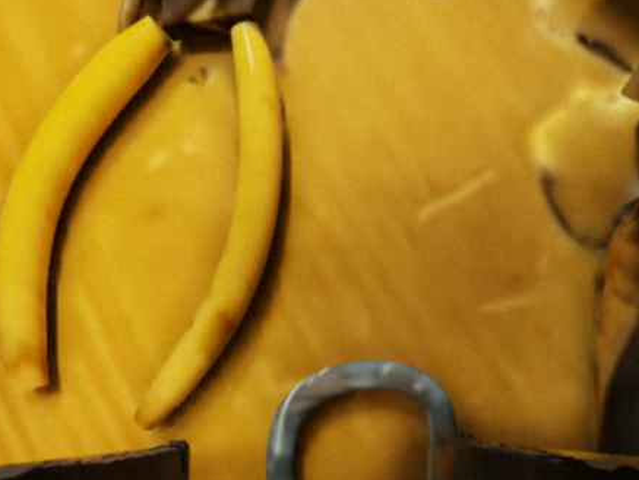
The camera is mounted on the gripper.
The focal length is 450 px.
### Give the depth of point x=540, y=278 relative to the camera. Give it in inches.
Roughly 3.3 in

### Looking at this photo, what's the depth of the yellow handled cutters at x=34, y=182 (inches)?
Roughly 3.3 in

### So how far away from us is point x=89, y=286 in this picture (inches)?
Roughly 3.5 in

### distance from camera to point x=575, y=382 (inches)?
Roughly 3.2 in

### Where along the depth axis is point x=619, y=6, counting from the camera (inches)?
Roughly 3.4 in

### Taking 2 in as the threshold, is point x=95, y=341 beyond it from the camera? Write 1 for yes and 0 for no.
1

